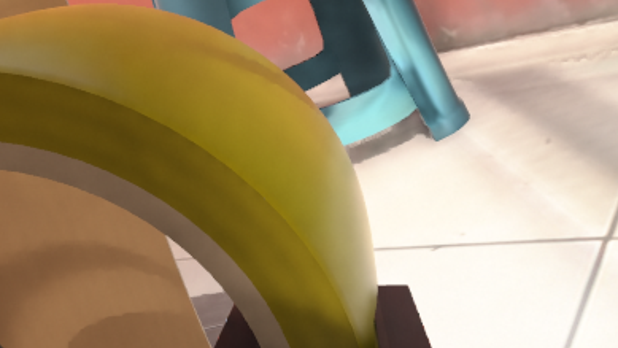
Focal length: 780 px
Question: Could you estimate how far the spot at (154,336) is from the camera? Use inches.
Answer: That's 11.0 in.

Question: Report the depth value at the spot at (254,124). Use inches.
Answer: That's 4.1 in.

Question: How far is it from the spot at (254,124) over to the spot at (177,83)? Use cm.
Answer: roughly 1.1 cm

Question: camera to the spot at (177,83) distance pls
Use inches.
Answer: Somewhere near 3.9 in.

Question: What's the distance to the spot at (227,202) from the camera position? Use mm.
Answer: 91 mm from the camera.

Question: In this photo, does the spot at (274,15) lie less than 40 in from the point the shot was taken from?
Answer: No.

